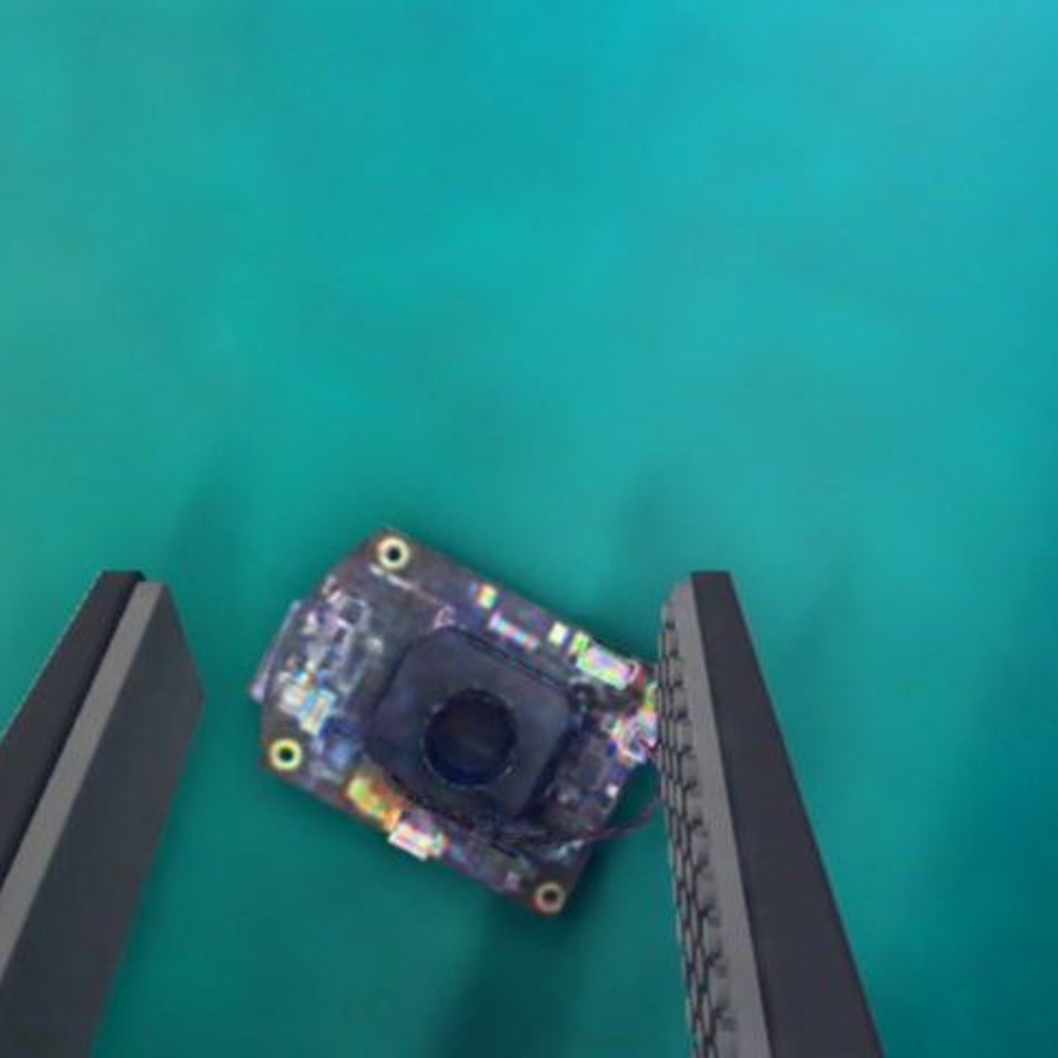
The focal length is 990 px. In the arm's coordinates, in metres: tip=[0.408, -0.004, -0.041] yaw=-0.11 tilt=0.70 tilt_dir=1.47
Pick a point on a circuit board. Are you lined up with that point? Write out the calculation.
Circuit board: at (373, 671)
Where the gripper would land if it went straight down: (445, 597)
Offset right in the image ≈ -0.011 m
Offset up in the image ≈ -0.011 m
Image right, in the arm's axes = (cos(yaw), sin(yaw)) = (cos(-0.11), sin(-0.11)) = (0.994, -0.110)
Image up, in the arm's axes = (-sin(yaw), cos(yaw)) = (0.110, 0.994)
Move = offset right * image right + offset up * image up = -0.011 * (0.994, -0.110) + (-0.011) * (0.110, 0.994) = (-0.012, -0.010) m
Goal = tip + move = (0.408, -0.004) + (-0.012, -0.010) = (0.396, -0.014) m
Distance to move = sqrt((-0.012)^2 + (-0.010)^2) = 0.016 m
Lined up (within 0.02 m)? 0.016 < 0.02, so yes
